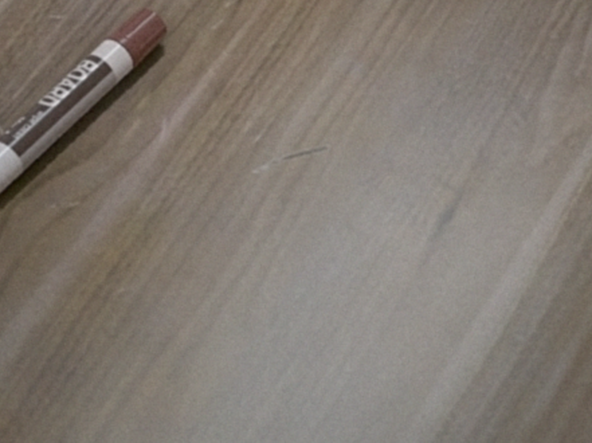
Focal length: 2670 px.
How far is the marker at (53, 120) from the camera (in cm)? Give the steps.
Physical span ≈ 1.8 cm
Edge pixels: (37, 103), (64, 132)
Apparent span = √((64 - 37)² + (132 - 103)²) = 40 px
Depth = focal length · physical span / apparent span = 2670 · 1.8 / 40 = 120.2 cm
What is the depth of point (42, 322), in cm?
117.5
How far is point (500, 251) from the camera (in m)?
1.216
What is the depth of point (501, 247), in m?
1.217
